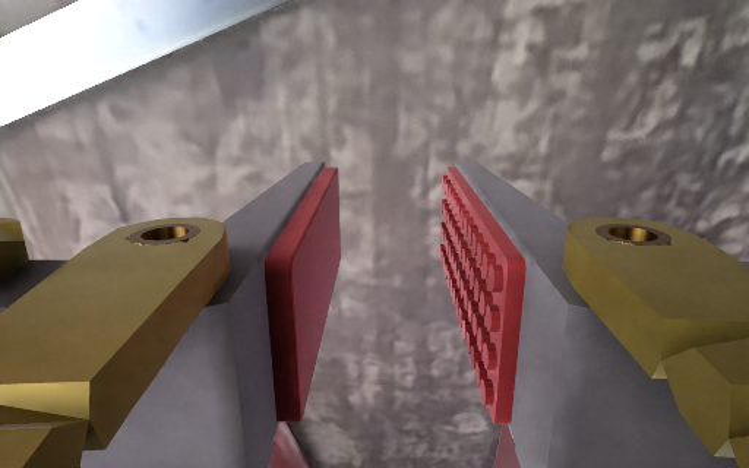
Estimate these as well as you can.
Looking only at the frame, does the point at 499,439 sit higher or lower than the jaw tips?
Lower
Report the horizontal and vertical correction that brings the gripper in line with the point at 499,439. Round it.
6 cm to the right / 16 cm down
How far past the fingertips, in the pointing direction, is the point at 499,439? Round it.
11 cm
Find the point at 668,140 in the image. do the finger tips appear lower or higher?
Lower
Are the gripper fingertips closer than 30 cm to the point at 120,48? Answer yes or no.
Yes
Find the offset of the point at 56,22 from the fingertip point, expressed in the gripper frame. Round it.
11 cm to the left / 5 cm up / 7 cm forward
